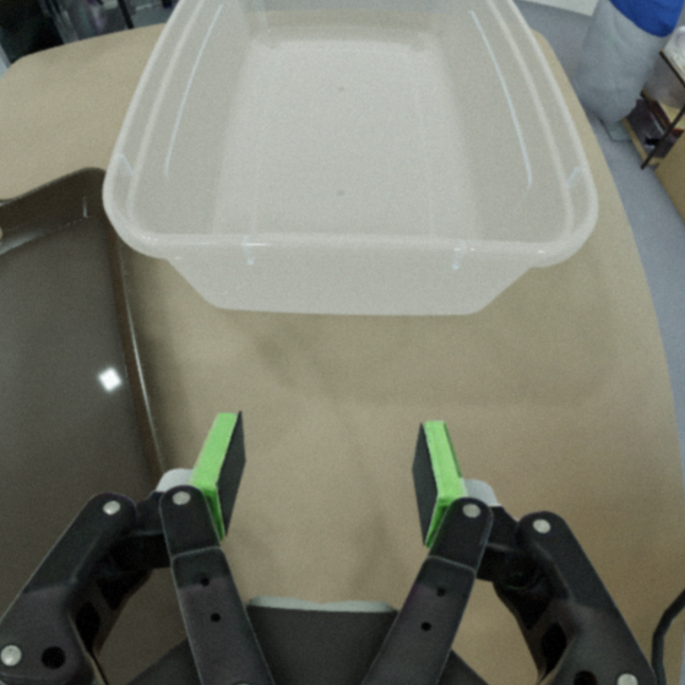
- Is the camera more than 40 cm away from the surface at (121, 664)?
(A) Yes
(B) No
- (B)
- please estimate depth for the clear plastic box at (433, 93)
(A) 65.7 cm
(B) 34.3 cm
- (B)
- Distance of the surface at (299, 525) from camera < 41 cm?
(A) No
(B) Yes
- (B)
- I'm trying to tell which is farther from the camera, the surface at (376, 416) or the surface at (634, 52).
(A) the surface at (634, 52)
(B) the surface at (376, 416)
- (A)
- Could you estimate how far the surface at (528, 360) is from the camera?
(A) 14.5 cm
(B) 26.5 cm
(C) 48.3 cm
- (B)
- How far does the camera sit from the surface at (536, 462)?
(A) 11.5 cm
(B) 24.3 cm
- (B)
- How far is the surface at (121, 664) to the clear plastic box at (433, 93)?
(A) 45.1 cm
(B) 14.0 cm
(C) 25.2 cm
- (A)
